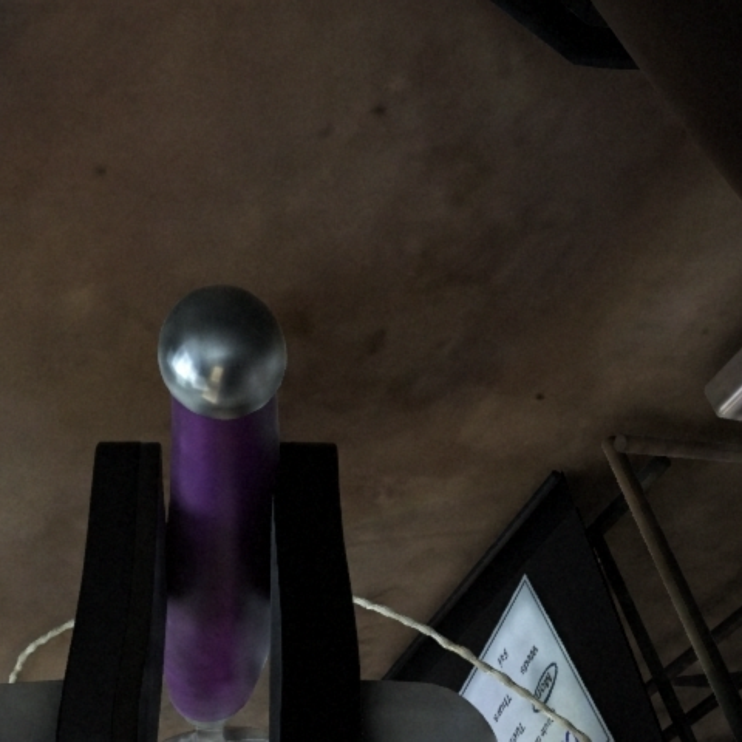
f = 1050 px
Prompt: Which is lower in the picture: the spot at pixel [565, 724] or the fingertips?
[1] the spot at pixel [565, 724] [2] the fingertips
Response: 1

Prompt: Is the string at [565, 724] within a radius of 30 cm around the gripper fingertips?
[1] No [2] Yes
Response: 2

